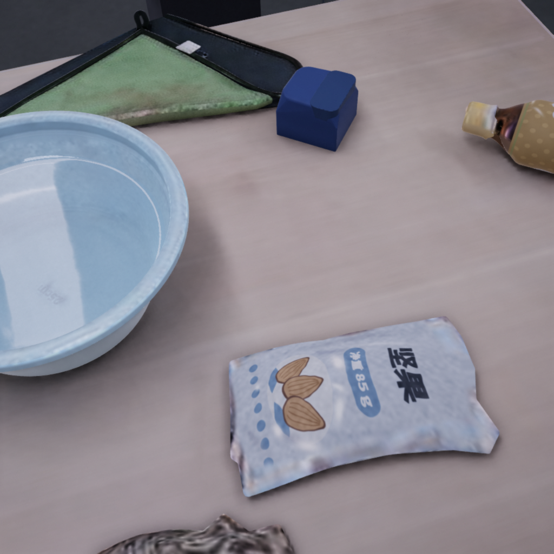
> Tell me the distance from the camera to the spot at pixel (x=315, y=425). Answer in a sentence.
The camera is 20 inches from the spot at pixel (x=315, y=425).
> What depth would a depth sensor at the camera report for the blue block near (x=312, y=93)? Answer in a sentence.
That's 27 inches.
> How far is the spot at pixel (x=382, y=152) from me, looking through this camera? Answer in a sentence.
The spot at pixel (x=382, y=152) sits about 28 inches away.
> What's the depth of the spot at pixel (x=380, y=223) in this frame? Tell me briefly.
Roughly 26 inches from the viewpoint.
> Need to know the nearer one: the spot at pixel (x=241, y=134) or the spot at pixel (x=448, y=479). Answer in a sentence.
That's the spot at pixel (x=448, y=479).
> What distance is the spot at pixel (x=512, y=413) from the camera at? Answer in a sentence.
It's 21 inches away.
